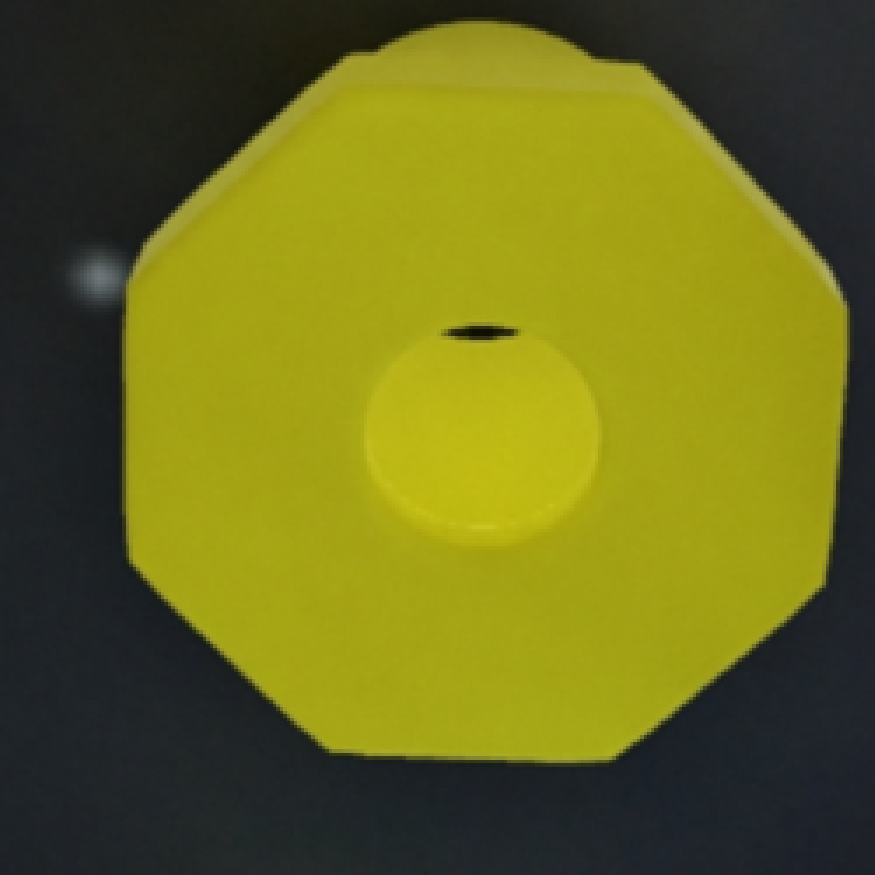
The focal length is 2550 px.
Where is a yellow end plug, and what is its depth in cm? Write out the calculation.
Pixel: (449, 607)
Opposite edges: (238, 150), (720, 673)
Span in pixels = sqrt((720 - 238)^2 + (673 - 150)^2) = 711 px
Real span: about 2.4 cm
Distance = focal length * real span / span in pixels = 2550 * 2.4 / 711 = 8.6 cm
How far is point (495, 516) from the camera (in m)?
0.092
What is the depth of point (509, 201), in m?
0.080
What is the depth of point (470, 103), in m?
0.079
